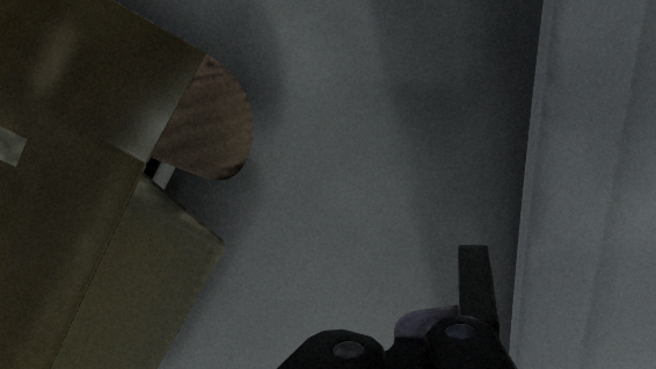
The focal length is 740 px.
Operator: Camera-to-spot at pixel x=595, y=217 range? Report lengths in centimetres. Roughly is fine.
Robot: 21
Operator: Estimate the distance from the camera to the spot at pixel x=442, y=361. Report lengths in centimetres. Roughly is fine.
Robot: 11
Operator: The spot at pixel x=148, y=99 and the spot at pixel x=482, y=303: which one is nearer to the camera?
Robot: spot at pixel x=482, y=303
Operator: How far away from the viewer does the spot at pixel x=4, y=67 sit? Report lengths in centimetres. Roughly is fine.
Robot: 22
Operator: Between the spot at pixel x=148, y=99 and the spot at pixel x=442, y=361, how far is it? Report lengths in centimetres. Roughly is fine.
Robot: 14
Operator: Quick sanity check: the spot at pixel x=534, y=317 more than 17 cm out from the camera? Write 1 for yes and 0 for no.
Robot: 1
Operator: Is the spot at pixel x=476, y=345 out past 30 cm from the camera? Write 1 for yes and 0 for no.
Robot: 0
